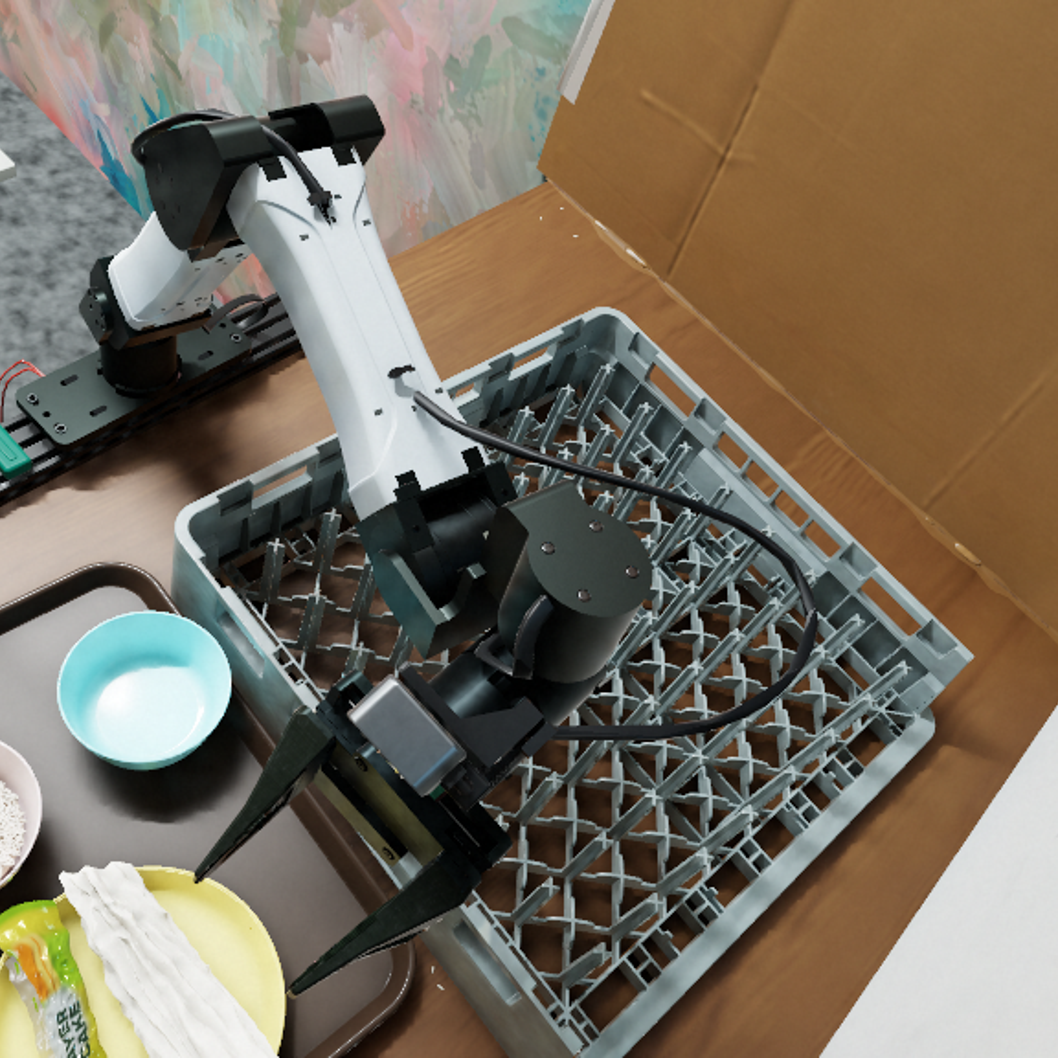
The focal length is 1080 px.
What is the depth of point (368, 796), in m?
0.483
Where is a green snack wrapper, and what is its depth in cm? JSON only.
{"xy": [56, 1001], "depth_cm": 67.7}
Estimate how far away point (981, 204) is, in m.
0.946
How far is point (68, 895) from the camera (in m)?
0.695
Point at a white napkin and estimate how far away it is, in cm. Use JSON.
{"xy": [199, 1016], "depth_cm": 68.8}
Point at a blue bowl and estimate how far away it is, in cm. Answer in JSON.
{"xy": [129, 665], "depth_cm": 82.6}
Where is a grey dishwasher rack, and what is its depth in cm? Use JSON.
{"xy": [704, 474], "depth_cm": 104.1}
